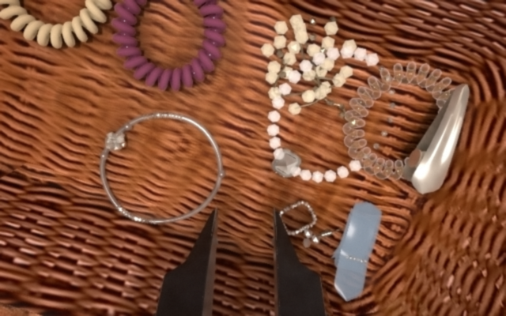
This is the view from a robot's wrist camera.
Gripper pointing at the pearly hair clip @ column 426, row 166 with under 2 inches of offset from its axis? True or false?
false
Gripper pointing at the thin silver bracelet @ column 108, row 142 with under 1.5 inches of offset from its axis? True or false?
false
Gripper pointing at the purple coil hair tie @ column 122, row 24 with under 1.3 inches of offset from its axis? True or false?
false
Gripper pointing at the clear coil hair tie @ column 365, row 101 with under 1.6 inches of offset from its axis? True or false?
false
Gripper pointing at the white bead bracelet @ column 287, row 167 with under 1.4 inches of offset from its axis? True or false?
true
Teleop check — nudging the hand 3 inches forward, would it still be short of the thin silver bracelet @ column 108, row 142? True or false?
false
